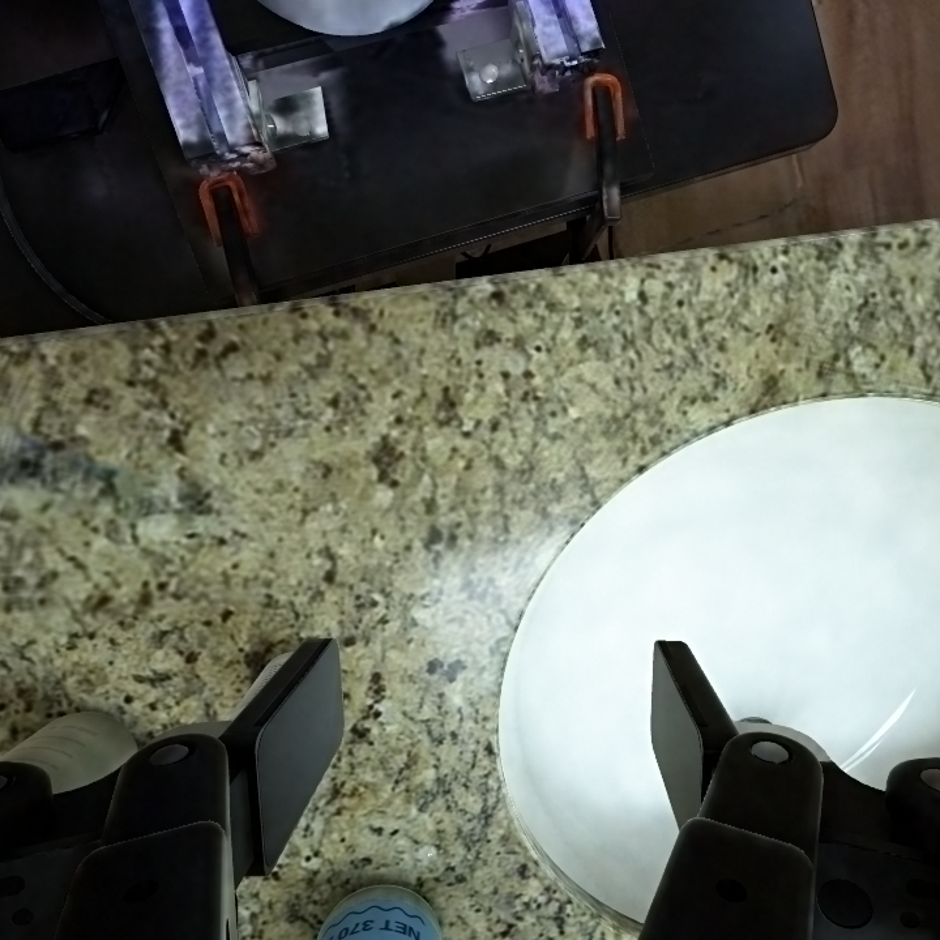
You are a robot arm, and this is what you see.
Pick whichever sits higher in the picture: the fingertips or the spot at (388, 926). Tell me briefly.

In the picture, the fingertips appear higher than the spot at (388, 926).

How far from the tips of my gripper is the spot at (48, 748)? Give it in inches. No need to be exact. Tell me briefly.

Distance is 11 inches.

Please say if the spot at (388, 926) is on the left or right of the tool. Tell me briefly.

Looks like left.

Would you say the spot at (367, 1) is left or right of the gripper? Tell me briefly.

Easy: left.

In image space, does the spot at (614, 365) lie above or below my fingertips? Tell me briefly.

In the picture, the spot at (614, 365) is above the fingertips.

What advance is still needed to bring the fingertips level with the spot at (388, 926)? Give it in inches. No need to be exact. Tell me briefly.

Close to 6 inches.

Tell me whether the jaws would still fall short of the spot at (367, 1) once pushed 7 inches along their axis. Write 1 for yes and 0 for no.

1

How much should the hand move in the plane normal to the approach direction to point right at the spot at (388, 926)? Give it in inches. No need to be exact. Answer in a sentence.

The gripper should go 3 inches to the left and 8 inches down.

